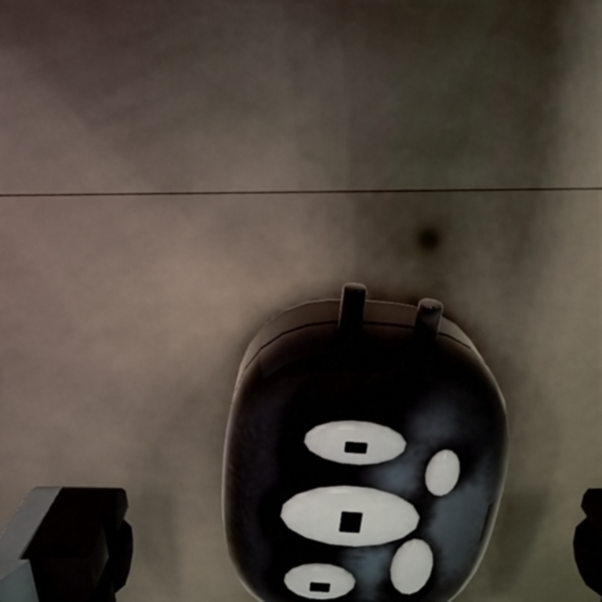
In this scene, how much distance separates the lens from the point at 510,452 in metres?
0.134

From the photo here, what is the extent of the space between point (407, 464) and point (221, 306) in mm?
49

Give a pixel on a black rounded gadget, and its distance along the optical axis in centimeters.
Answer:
(418,443), 9.8 centimeters

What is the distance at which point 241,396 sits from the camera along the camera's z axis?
0.104m

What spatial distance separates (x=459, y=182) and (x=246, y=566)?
3.33 inches

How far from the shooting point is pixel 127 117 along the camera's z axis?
106mm

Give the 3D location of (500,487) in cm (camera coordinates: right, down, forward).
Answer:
(3.7, 3.5, 10.6)

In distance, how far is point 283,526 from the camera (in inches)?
4.12

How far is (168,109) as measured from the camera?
0.346 feet

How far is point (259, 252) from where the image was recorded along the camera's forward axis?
11.6 cm

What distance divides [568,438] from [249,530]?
7.7 centimetres

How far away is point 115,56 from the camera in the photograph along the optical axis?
0.102 m

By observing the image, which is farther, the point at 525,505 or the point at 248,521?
the point at 525,505

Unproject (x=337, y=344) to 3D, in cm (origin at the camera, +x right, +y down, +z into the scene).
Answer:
(0.6, 0.8, 9.9)

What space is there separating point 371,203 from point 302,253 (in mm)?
17

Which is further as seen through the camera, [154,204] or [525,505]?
[525,505]

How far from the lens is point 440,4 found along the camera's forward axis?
9.9 cm

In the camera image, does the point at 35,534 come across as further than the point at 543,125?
No
